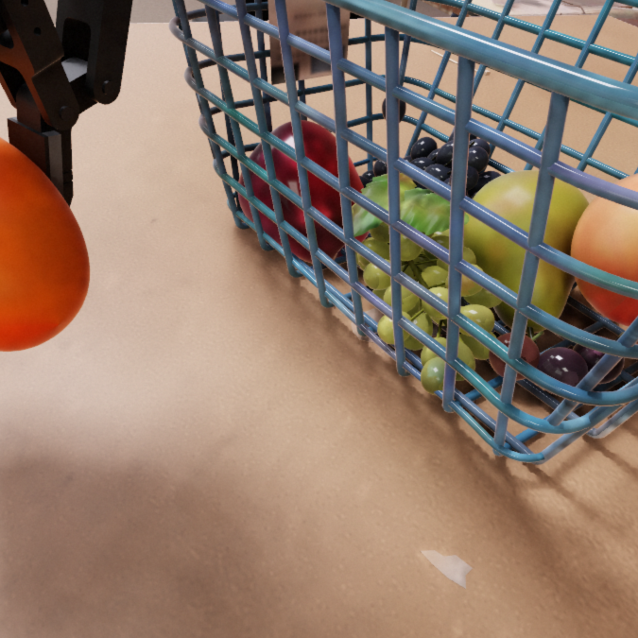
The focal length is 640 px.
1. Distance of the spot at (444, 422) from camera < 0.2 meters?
Nope.
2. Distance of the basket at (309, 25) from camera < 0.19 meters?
Nope.
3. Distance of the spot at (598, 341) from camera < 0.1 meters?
Nope.
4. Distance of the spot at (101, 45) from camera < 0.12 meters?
Nope.
